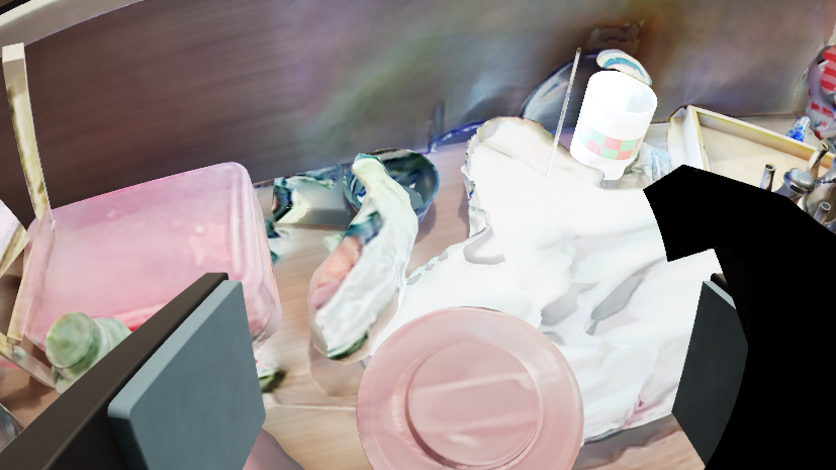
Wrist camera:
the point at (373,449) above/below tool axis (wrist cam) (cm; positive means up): -11.9
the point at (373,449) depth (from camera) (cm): 23.6
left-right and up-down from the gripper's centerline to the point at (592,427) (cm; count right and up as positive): +11.1, -18.8
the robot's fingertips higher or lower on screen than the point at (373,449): higher
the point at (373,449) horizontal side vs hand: left
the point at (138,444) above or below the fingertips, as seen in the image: below
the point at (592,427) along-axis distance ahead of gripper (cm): 21.3
